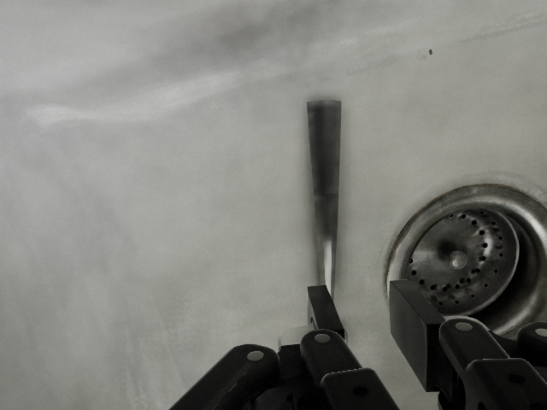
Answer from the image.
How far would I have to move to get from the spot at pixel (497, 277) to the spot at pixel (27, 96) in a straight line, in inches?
about 12.1 inches

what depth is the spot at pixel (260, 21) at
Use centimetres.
about 21.8 centimetres

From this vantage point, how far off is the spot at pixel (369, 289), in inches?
about 10.5 inches

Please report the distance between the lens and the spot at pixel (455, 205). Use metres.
about 0.259 metres

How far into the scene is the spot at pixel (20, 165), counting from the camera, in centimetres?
about 23.1 centimetres

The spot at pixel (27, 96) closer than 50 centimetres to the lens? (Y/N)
Y

